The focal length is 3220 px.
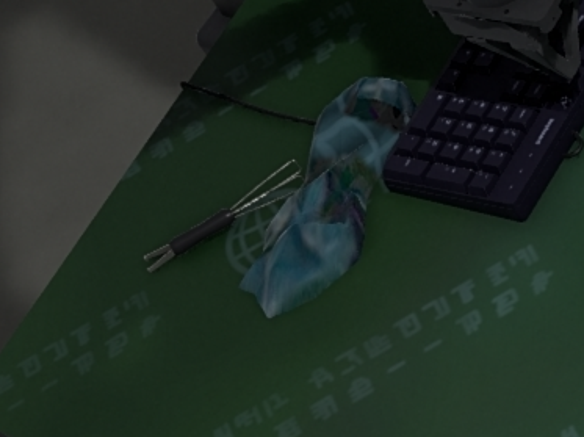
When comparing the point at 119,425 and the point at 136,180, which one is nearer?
the point at 119,425

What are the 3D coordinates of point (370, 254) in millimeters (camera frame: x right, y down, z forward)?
(54, 25, 2242)

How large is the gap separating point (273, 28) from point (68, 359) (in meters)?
0.309

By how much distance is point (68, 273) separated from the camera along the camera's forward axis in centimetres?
236.9

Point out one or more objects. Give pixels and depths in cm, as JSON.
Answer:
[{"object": "blue cloth", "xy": [337, 210], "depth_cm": 227.2}, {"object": "keycap puller", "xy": [194, 238], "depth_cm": 231.7}]

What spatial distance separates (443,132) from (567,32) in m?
0.129

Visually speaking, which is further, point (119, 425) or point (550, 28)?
point (119, 425)

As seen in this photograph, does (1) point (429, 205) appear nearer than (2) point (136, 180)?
Yes

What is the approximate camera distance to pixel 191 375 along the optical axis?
2.248m

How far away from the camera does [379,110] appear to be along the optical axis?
7.577ft

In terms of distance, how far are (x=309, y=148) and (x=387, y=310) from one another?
7.22 inches

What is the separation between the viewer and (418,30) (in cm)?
235.9

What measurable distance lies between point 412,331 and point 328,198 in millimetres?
151

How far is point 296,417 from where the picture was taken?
2180mm

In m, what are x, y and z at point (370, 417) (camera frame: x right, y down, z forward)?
(0.052, 0.133, 2.150)

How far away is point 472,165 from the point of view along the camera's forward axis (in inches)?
87.47

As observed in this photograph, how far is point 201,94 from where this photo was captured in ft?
7.952

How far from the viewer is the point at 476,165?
221.9 cm
